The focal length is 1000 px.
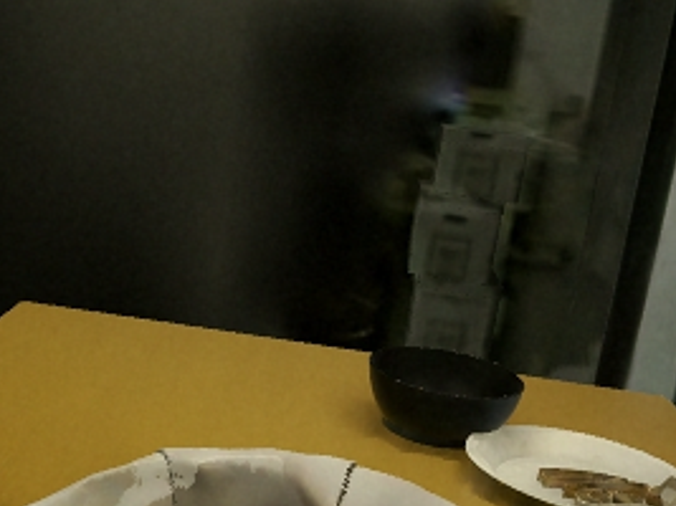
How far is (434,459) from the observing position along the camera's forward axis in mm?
1058

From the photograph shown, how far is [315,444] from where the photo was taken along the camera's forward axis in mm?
1044

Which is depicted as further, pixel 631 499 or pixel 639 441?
pixel 639 441

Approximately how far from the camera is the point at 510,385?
116.2 centimetres

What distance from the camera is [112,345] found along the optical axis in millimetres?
1267

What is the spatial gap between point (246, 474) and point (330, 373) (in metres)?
0.61

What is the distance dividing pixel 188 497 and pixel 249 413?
41.7cm

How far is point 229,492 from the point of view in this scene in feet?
2.28

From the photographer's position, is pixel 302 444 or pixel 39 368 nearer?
pixel 302 444

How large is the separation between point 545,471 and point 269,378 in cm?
35.8

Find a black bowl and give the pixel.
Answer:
[436,408]

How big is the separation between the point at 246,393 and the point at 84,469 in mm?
306

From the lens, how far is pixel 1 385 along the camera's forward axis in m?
1.06

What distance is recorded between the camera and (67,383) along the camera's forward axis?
1.10 meters

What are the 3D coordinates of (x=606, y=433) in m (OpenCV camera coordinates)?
(0.315, 0.216, 1.235)

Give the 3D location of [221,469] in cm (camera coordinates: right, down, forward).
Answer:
(-8.1, 15.0, 69.1)

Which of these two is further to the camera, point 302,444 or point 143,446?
point 302,444

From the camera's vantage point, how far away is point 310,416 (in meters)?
1.12
